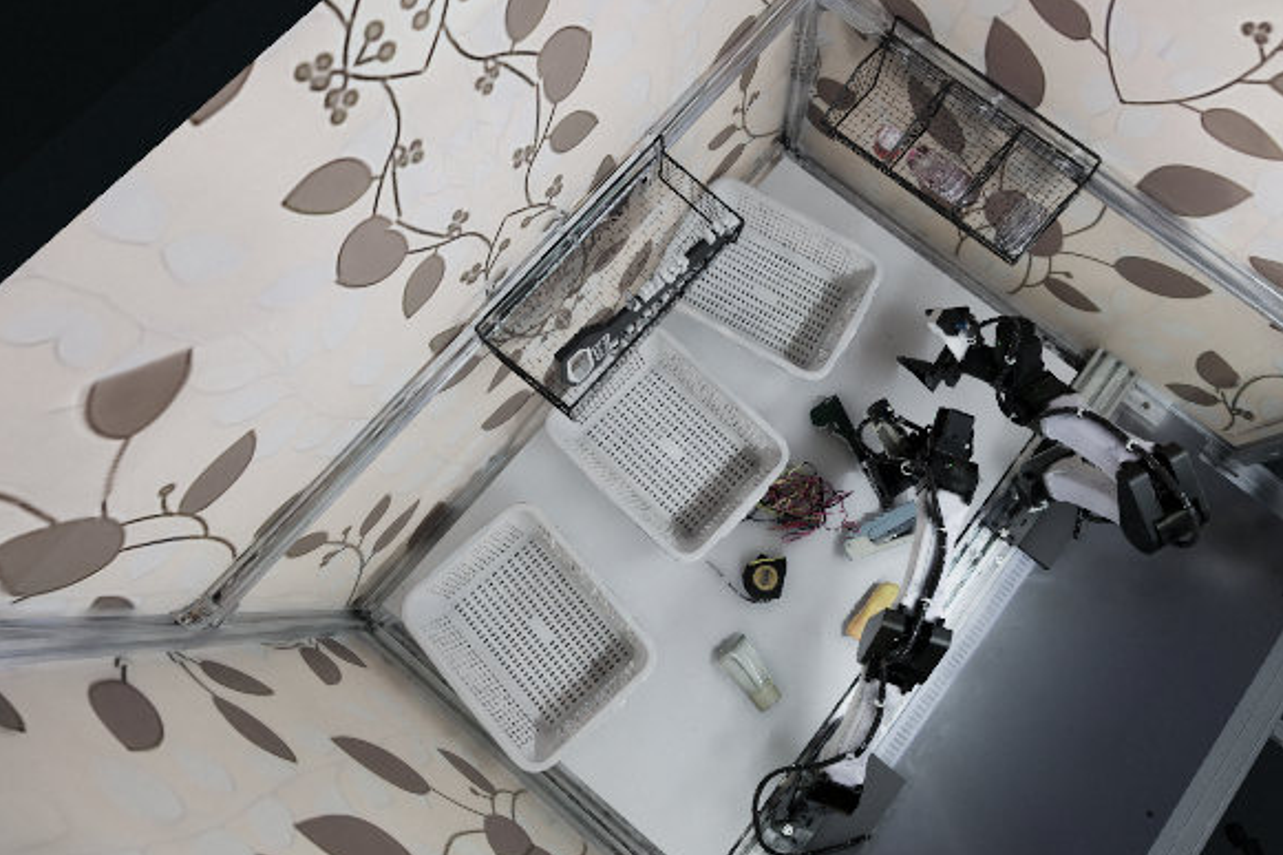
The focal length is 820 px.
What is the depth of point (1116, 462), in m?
1.086
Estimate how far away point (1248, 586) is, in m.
1.441
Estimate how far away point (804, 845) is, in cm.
128.9
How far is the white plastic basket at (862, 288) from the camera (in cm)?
149.9
